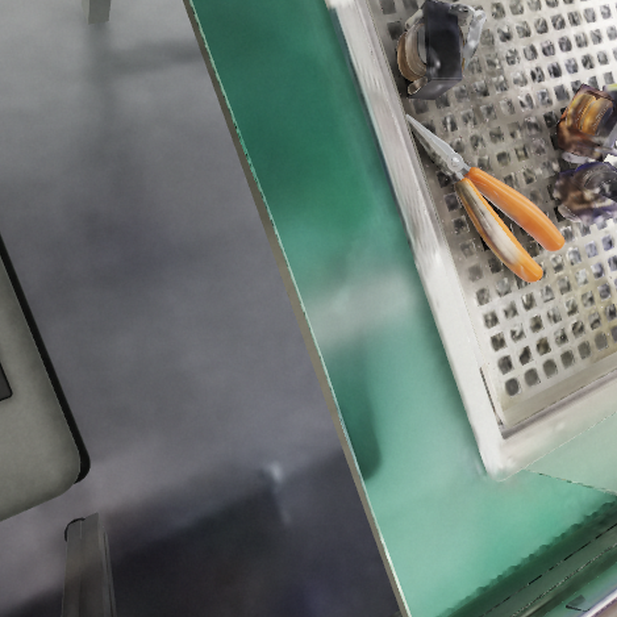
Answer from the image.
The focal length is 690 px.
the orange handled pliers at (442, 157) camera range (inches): 17.6
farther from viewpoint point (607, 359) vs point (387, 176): point (607, 359)
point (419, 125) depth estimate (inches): 17.6
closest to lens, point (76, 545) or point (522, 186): point (522, 186)
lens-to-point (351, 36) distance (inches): 16.8
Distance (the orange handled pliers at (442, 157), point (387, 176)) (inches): 1.8
